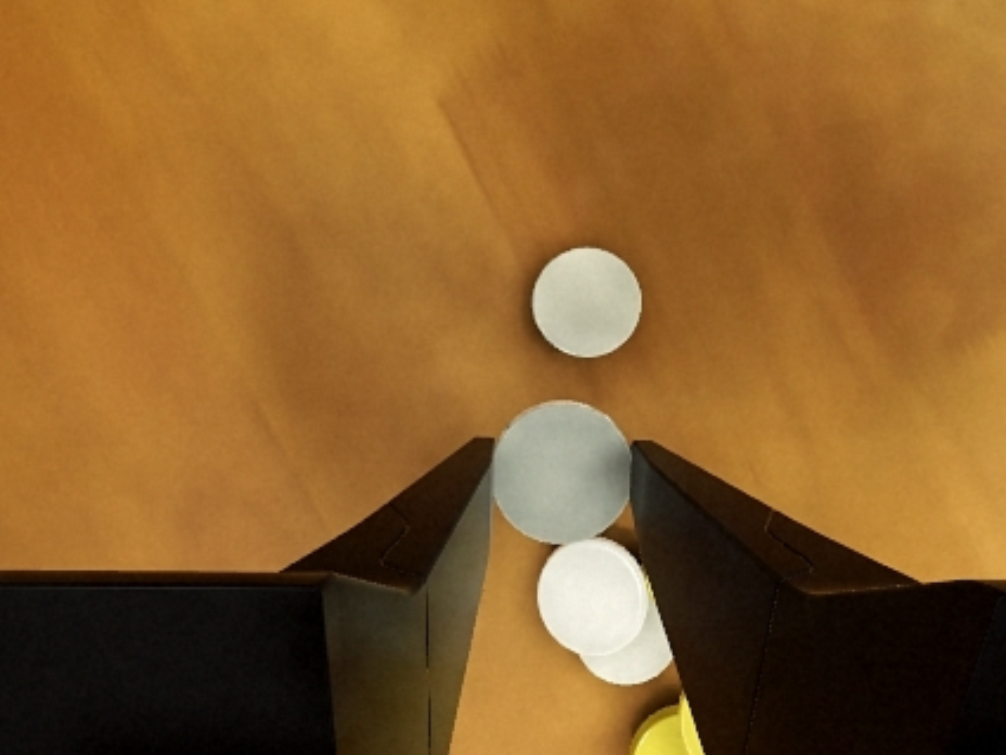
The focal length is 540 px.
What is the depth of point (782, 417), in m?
0.15
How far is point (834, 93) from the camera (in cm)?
14.5
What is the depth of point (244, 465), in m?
0.14
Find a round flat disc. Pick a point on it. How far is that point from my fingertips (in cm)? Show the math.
Where the fingertips would meet: pixel (558, 465), depth ≈ 10.8 cm
Round flat disc: pixel (545, 484), depth ≈ 10.5 cm
Forward = object depth − fingertip depth = 10.5 − 10.8 = -0.3 cm
Right of the fingertips ≈ -0.2 cm
Down from the fingertips ≈ 0.3 cm
Straight-line distance = √(forward² + right² + down²) = √((-0.3)² + (-0.2)² + 0.3²) = 0.5 cm
